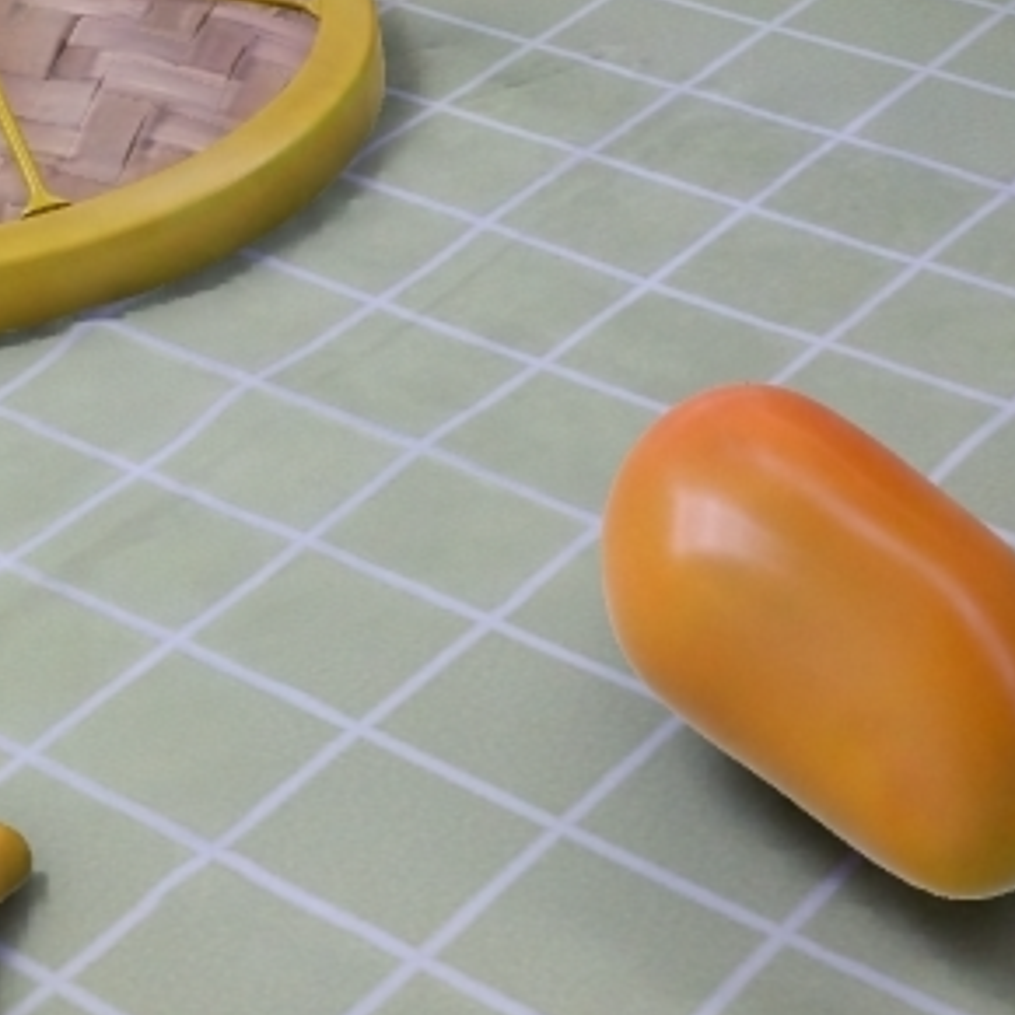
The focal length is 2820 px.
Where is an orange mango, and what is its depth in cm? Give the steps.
Location: (803, 659)
Opposite edges: (758, 773), (959, 504)
Apparent size = √((959 - 758)² + (773 - 504)²) = 336 px
True size ≈ 5.7 cm
Depth = focal length · true size / apparent size = 2820 · 5.7 / 336 = 47.8 cm
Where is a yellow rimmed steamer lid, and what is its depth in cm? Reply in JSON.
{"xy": [99, 141], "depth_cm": 65.3}
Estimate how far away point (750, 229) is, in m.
0.650
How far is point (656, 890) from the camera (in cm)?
48.3
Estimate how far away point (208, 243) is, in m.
0.649
